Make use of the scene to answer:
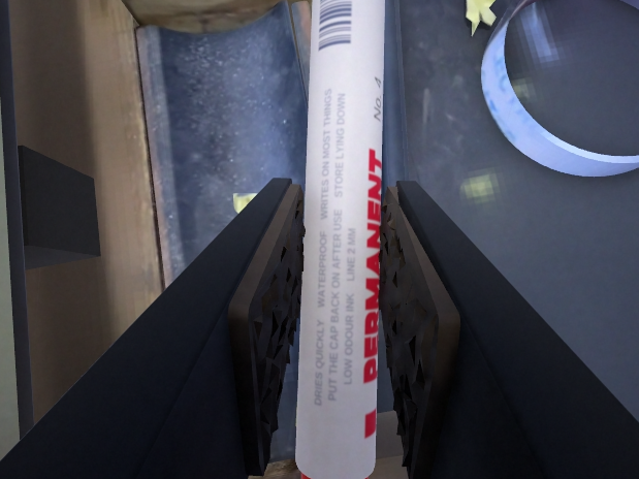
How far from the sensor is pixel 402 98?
6.59 inches

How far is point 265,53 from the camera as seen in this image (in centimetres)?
15.0

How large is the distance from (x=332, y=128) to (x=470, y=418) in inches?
2.31

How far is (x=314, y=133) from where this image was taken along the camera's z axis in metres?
0.077

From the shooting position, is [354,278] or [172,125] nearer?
[354,278]

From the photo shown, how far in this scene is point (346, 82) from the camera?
74 millimetres

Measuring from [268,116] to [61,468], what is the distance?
144 millimetres

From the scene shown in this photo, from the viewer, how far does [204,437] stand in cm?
2.9

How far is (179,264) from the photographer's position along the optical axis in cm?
13.1

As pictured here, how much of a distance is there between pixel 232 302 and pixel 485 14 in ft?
0.678

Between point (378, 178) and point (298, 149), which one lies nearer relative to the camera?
point (378, 178)

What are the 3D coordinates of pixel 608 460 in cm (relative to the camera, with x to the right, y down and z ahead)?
(1.6, 1.2, 2.0)

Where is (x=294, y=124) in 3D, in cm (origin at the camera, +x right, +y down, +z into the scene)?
(-1.0, -4.5, 14.1)

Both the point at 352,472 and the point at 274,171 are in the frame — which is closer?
the point at 352,472

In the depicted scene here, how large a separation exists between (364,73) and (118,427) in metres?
0.073

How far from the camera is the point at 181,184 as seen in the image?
0.455ft

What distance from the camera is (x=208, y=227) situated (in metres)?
0.140

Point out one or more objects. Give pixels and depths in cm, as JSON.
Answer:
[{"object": "white tape ring", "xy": [585, 163], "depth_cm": 15.8}, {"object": "yellow scrap", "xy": [473, 8], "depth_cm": 18.0}, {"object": "white marker", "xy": [343, 444], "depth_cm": 6.8}]
